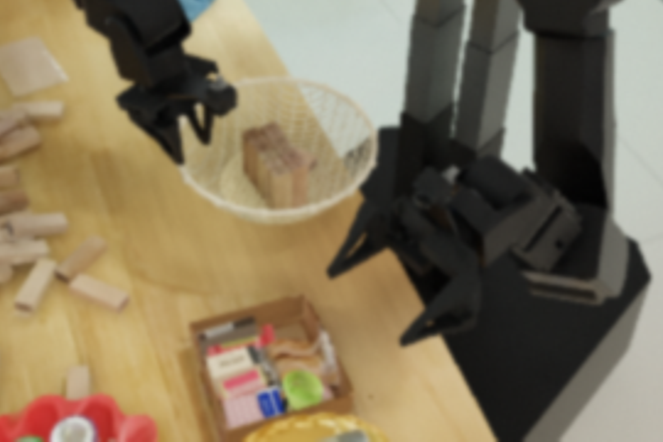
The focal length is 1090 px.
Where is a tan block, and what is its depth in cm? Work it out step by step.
Position in the image: (106, 295)
Edges: (71, 281), (127, 305)
Apparent size = sqrt((127 - 71)^2 + (305 - 281)^2) = 61 px
Physical size ≈ 7.0 cm
Distance = focal length * physical size / apparent size = 1090 * 7.0 / 61 = 125.1 cm
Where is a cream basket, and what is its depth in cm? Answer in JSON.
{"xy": [236, 185], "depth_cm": 134.7}
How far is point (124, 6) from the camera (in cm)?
111.8
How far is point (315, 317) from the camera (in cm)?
116.0
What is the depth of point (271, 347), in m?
1.14
